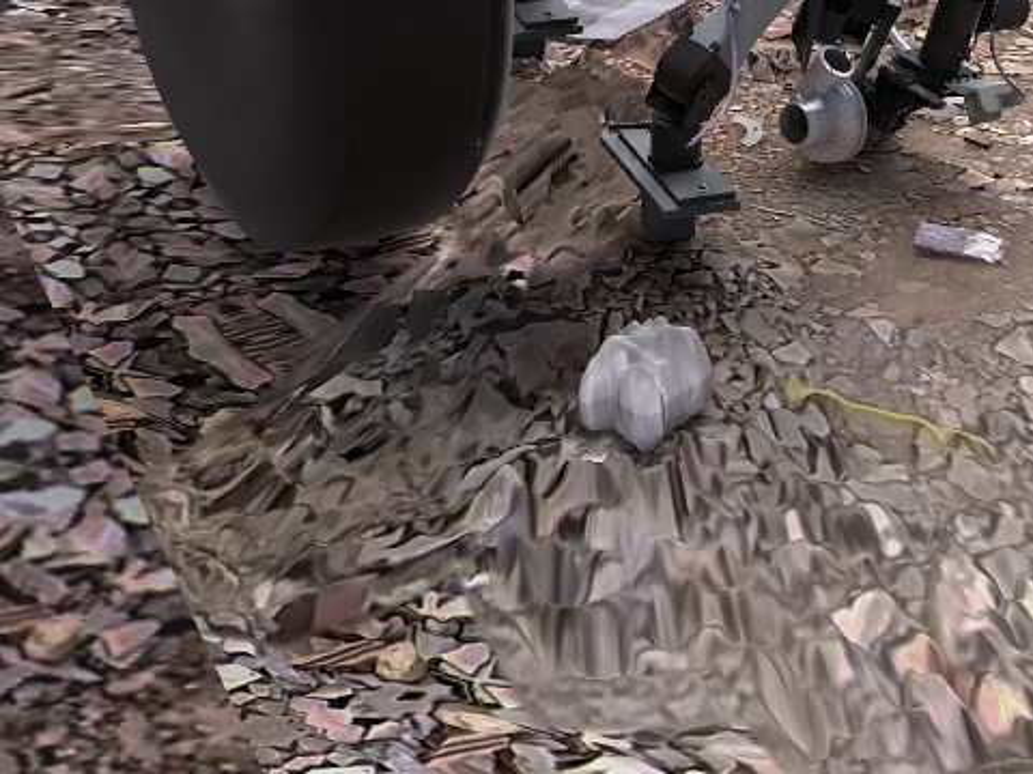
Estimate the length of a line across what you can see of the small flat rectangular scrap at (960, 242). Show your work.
Actual size ≈ 11.6 cm
Opposite edges: (916, 235), (1009, 250)
Size in pixels = √((1009 - 916)² + (250 - 235)²) = 94 px
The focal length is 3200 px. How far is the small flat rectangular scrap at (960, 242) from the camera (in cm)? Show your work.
Distance = focal length × actual size / size in pixels = 3200 × 11.6 / 94 = 394.9 cm
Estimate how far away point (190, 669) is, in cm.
306.7
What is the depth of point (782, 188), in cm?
407.2
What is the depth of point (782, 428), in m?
3.526
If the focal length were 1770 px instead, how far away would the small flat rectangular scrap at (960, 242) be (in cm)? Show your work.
Distance = focal length × actual size / size in pixels = 1770 × 11.6 / 94 = 218.4 cm
